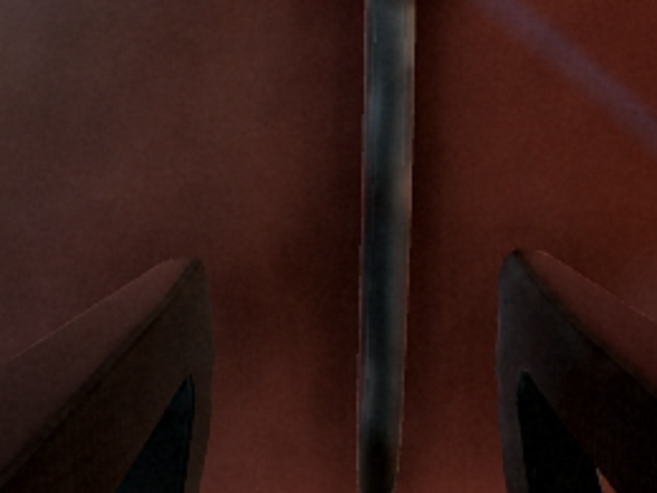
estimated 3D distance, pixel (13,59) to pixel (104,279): 3 cm.
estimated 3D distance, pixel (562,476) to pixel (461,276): 4 cm.
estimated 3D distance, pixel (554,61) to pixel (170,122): 5 cm.
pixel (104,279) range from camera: 10 cm.
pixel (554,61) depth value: 9 cm.
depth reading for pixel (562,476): 7 cm.
